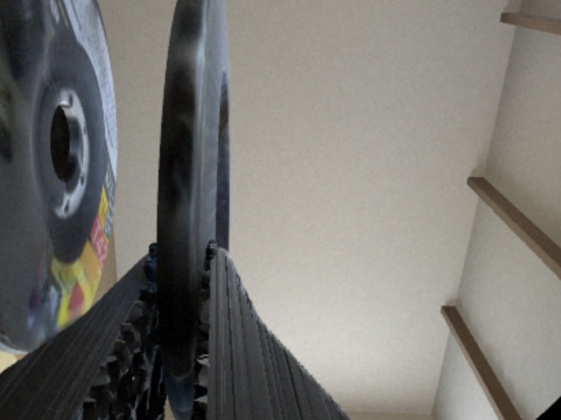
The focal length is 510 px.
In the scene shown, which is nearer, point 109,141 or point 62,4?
point 62,4

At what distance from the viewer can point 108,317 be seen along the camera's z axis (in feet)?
0.235

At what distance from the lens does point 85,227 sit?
154 millimetres

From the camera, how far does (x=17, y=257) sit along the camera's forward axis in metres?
0.104

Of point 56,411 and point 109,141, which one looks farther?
point 109,141

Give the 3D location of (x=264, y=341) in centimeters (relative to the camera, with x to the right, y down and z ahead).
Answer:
(-0.2, 1.7, 6.6)

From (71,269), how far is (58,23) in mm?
66

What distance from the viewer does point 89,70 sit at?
15.2cm

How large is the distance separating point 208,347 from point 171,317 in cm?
2.1

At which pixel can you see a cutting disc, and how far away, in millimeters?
(19, 47), 102 millimeters

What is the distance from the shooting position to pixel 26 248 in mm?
109

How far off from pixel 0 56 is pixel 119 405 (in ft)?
0.233

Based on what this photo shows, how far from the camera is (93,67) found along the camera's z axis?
154 mm

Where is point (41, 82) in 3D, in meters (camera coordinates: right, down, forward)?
(-0.059, -0.032, 0.121)

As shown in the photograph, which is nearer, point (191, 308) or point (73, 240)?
point (191, 308)

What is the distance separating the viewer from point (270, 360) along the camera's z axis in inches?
2.45

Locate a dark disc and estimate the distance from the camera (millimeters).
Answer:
(197, 194), 86 millimeters

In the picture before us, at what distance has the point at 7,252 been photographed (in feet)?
0.327
